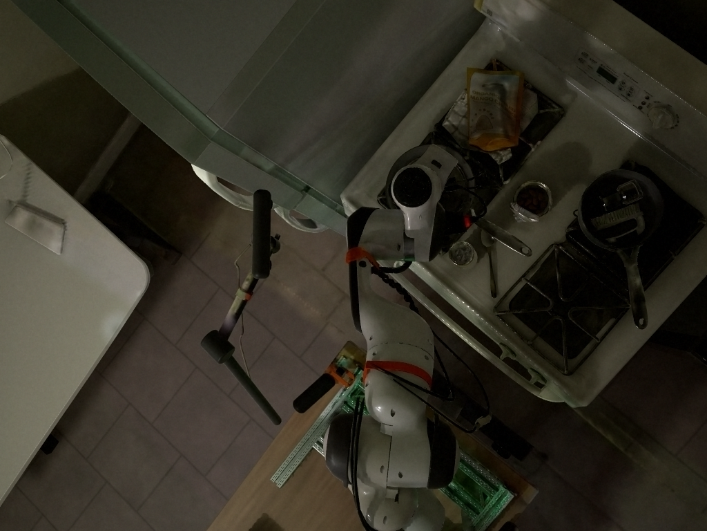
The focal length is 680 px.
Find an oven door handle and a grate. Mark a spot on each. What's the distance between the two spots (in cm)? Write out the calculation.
Oven door handle: pixel (525, 384), depth ≈ 167.7 cm
Grate: pixel (547, 323), depth ≈ 151.0 cm
Offset across the image ≈ 16.3 cm
Depth offset = 167.7 - 151.0 = 16.7 cm
Straight-line distance = √(offset across the image² + depth offset²) = √(16.3² + 16.7²) = 23.3 cm
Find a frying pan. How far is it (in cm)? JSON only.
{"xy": [516, 243], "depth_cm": 146.7}
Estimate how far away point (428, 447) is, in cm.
105.2
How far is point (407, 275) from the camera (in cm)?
254.7
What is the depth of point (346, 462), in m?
1.061
